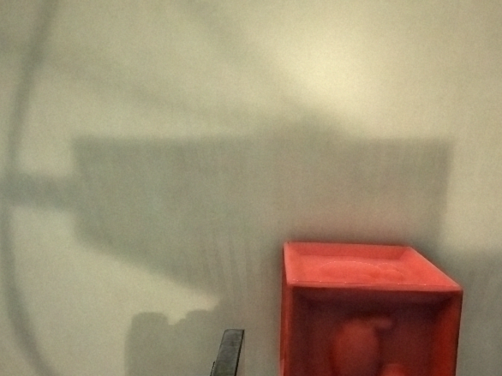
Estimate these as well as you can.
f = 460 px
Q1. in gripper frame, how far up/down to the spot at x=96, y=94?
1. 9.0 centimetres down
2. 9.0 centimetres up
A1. 2

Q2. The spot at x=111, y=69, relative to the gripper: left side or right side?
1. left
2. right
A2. 1

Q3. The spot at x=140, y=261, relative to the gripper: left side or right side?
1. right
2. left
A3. 2

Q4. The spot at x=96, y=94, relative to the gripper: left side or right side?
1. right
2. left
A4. 2

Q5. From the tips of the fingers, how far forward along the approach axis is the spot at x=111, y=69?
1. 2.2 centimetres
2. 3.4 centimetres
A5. 2

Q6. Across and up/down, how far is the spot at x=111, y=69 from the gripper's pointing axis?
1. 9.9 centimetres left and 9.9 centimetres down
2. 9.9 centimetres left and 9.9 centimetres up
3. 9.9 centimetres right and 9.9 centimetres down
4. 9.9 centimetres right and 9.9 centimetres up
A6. 2

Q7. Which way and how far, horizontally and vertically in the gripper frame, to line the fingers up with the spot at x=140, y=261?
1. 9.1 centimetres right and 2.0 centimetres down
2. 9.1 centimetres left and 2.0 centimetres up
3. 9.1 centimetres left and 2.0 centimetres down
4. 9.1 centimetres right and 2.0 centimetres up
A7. 2

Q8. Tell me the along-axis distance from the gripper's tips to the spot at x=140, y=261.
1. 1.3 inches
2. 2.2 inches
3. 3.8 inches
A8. 1

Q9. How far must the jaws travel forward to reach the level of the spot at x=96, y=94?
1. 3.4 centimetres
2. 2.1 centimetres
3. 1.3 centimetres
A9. 1

